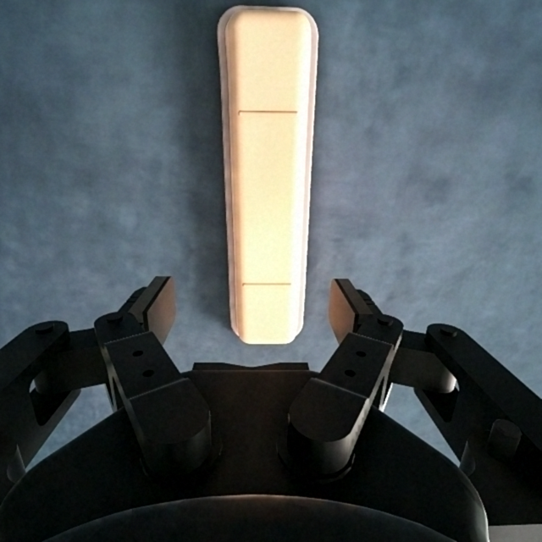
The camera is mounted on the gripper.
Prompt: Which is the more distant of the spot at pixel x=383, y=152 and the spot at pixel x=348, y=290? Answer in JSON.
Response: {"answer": "spot at pixel x=383, y=152"}

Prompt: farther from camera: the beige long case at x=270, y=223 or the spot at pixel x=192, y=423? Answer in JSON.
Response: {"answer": "beige long case at x=270, y=223"}

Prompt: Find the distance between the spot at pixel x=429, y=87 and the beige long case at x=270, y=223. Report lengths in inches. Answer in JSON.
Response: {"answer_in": 5}

